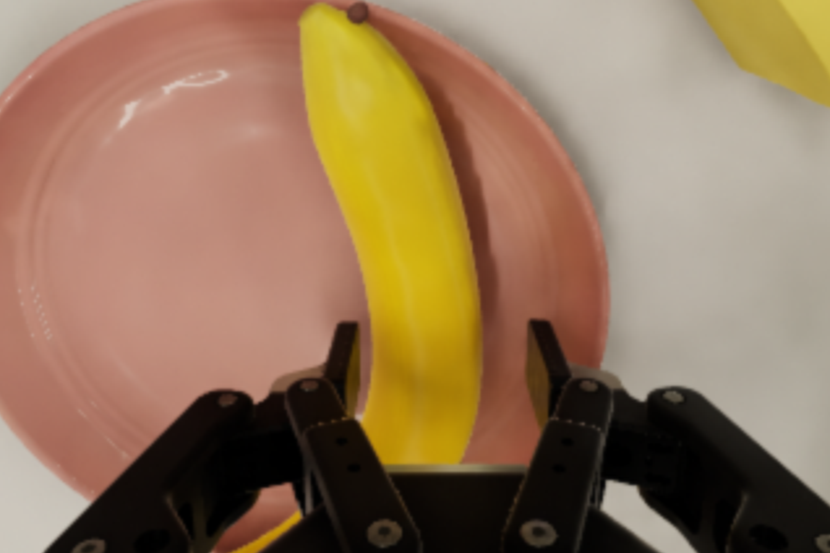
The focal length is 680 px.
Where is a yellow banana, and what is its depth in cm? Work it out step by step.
Pixel: (431, 366)
Endpoints: (352, 239), (466, 219)
Size in pixels = √((466 - 352)² + (239 - 219)²) = 116 px
Physical size ≈ 3.2 cm
Depth = focal length · physical size / size in pixels = 680 · 3.2 / 116 = 18.8 cm
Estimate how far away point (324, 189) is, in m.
0.21
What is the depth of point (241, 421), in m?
0.15
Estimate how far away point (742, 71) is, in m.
0.21
